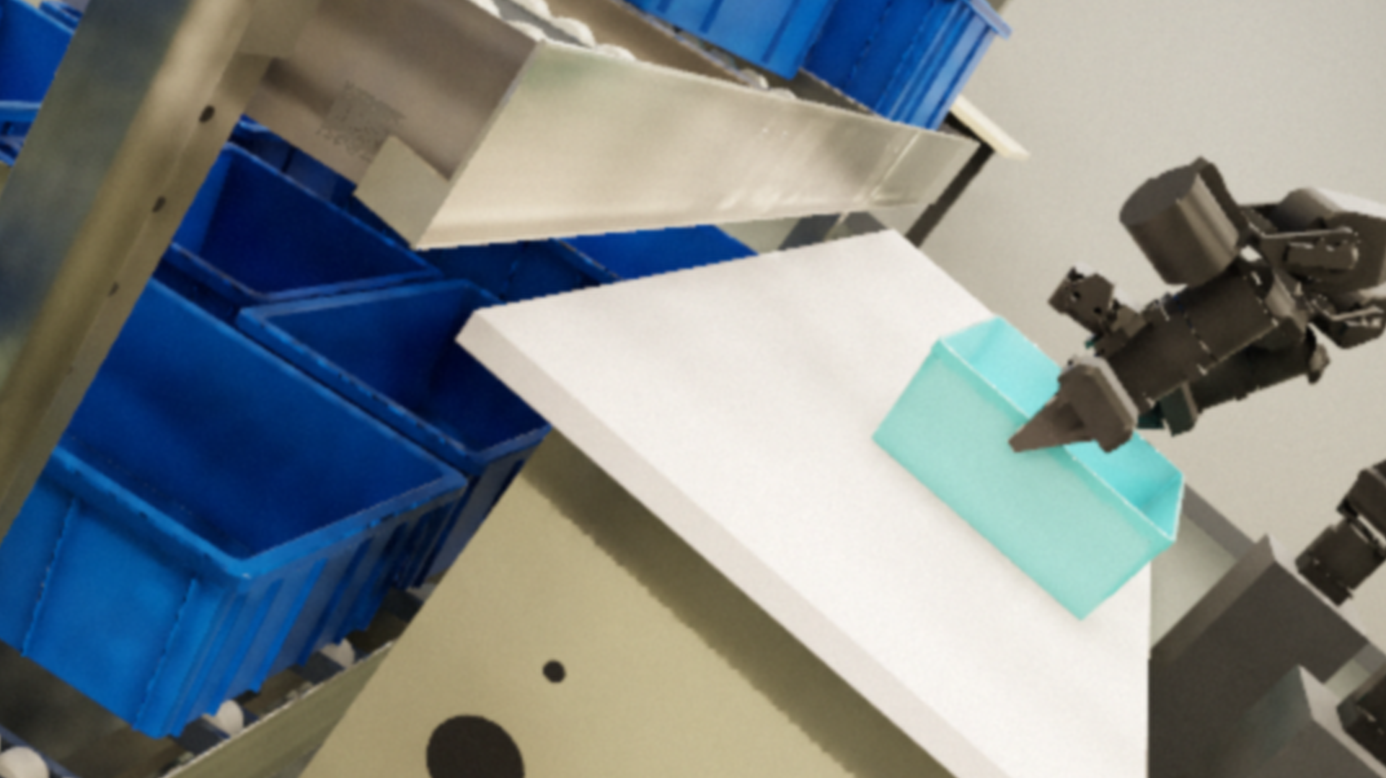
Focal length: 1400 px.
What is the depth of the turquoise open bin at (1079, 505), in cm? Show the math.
True size ≈ 22.6 cm
Opposite edges: (920, 363), (1150, 563)
Size in pixels = √((1150 - 920)² + (563 - 363)²) = 305 px
Distance = focal length · true size / size in pixels = 1400 · 22.6 / 305 = 103.7 cm
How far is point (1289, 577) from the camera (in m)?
1.58
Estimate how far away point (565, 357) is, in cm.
79.9
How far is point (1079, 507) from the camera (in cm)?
104.1
